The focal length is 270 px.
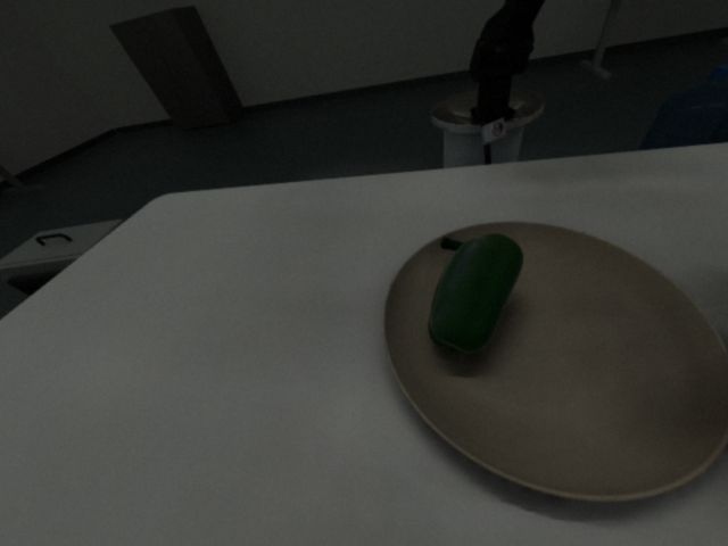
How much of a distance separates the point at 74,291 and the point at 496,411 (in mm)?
547

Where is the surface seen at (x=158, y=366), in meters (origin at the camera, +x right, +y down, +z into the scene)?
(-0.199, 0.093, 0.280)

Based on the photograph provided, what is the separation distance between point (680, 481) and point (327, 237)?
35.3 cm

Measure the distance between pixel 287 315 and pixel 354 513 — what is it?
0.18 m

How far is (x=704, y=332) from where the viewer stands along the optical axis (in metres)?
0.16

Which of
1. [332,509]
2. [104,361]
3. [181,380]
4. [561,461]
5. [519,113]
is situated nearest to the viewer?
[561,461]

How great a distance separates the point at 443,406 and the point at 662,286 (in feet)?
0.63

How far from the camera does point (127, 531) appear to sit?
0.623ft

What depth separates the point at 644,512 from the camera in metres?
0.13

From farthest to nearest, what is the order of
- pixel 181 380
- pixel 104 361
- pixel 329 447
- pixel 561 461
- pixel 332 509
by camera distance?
1. pixel 104 361
2. pixel 181 380
3. pixel 329 447
4. pixel 332 509
5. pixel 561 461

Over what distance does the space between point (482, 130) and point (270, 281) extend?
1.580ft

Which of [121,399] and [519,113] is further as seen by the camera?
[519,113]

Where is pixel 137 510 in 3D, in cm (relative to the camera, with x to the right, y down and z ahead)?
(-15.5, 16.4, 19.7)

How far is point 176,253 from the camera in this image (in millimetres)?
420

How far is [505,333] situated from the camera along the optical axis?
0.698 feet

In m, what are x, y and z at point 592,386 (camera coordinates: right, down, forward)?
(0.159, 0.078, 0.173)

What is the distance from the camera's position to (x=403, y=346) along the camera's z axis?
0.22 meters

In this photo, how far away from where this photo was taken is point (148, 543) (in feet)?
0.60

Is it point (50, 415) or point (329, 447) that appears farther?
point (50, 415)

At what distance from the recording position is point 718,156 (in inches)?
12.12

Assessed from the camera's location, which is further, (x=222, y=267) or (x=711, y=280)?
(x=222, y=267)

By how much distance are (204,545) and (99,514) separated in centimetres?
8.9

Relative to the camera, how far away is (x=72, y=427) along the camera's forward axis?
25.5 cm
